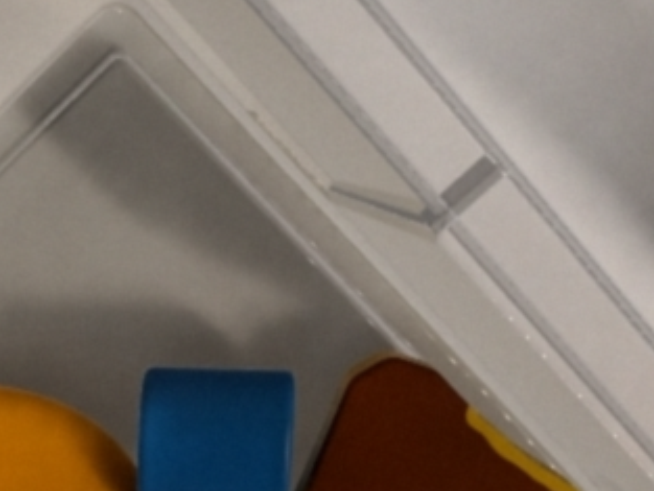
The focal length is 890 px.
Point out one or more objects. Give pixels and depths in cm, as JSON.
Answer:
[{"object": "blue block", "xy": [197, 435], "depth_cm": 17.4}]

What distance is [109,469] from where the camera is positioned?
185mm

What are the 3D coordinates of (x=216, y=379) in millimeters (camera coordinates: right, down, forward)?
(-22, 27, 178)

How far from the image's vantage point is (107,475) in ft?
0.605

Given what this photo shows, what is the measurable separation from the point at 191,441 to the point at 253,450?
0.041ft

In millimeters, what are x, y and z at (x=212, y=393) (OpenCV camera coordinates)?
(-23, 30, 176)

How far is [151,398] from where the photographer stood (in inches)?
6.86

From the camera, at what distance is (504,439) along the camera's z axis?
190 mm

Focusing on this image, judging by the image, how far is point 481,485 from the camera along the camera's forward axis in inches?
7.51

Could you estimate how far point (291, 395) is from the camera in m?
0.177

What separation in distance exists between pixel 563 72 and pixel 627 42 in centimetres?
1.4

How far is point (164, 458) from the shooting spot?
0.174 meters

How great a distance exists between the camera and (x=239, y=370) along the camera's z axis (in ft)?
0.592
